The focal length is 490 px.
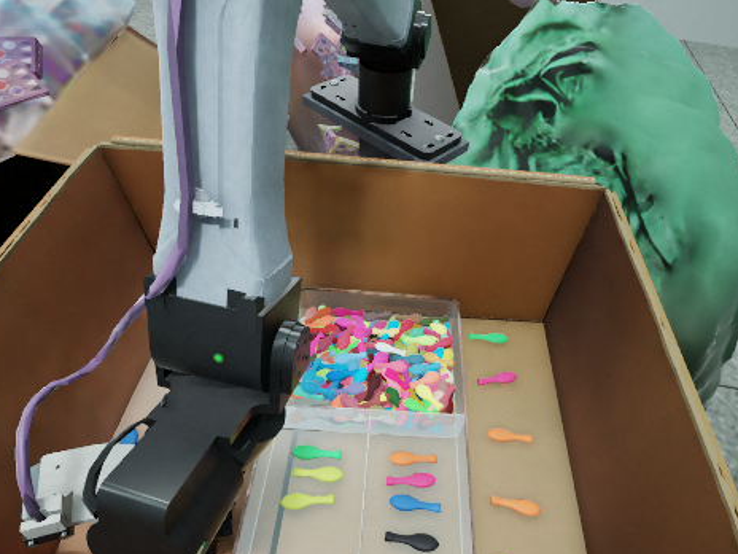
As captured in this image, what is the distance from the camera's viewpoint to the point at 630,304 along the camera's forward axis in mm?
382

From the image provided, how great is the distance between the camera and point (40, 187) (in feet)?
4.763

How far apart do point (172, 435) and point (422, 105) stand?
1.225m

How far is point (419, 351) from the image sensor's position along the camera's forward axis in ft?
1.796

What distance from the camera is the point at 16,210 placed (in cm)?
138.0

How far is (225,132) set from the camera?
0.231m

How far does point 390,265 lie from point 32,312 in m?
0.324

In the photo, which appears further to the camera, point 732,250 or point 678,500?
point 732,250

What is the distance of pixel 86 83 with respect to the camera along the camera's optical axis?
2.748 feet

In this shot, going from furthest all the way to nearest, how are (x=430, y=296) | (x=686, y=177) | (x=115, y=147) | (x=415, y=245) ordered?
(x=686, y=177) > (x=430, y=296) > (x=415, y=245) > (x=115, y=147)

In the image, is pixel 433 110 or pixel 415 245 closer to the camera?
pixel 415 245

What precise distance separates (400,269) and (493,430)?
20.4cm

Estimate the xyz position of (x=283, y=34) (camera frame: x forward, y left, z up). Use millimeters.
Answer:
(236, 38, 113)

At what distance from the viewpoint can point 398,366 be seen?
0.524 metres

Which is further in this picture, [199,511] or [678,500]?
[678,500]

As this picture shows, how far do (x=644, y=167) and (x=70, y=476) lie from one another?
0.859 meters

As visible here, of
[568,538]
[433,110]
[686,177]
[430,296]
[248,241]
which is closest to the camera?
[248,241]

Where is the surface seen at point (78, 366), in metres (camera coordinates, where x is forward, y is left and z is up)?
(0.444, 0.248, -0.079)

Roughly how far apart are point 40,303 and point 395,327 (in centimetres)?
33.1

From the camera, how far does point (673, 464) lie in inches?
11.99

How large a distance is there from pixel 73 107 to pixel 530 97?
723mm

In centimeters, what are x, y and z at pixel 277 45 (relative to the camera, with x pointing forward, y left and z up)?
(23.3, 4.1, 10.7)

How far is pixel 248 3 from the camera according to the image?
209mm
